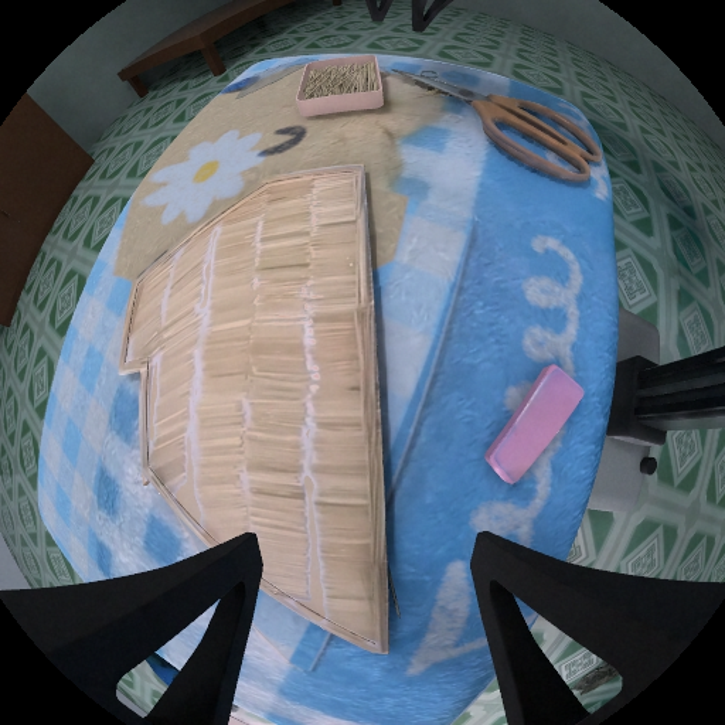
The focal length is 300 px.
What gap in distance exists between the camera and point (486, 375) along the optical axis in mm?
154

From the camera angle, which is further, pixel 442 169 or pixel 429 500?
pixel 442 169

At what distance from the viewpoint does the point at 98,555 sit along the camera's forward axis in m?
0.147

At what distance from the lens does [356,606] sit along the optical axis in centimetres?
12.5

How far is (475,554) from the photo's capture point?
68 millimetres

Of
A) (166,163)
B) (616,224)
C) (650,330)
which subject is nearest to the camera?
(166,163)

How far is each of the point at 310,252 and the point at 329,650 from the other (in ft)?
0.825

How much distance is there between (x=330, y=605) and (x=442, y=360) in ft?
0.500

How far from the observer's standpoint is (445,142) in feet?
0.616

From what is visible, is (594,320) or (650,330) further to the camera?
(650,330)

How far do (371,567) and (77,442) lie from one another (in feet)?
0.865

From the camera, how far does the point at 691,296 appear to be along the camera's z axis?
655 millimetres

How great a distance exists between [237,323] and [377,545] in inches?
5.72

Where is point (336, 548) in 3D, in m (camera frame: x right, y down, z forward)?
(-0.014, 0.097, 0.133)

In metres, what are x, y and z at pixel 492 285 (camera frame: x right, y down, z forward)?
(0.077, -0.046, 0.162)

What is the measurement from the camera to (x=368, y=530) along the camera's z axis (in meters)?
0.134

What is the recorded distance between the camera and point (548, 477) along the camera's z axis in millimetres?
138
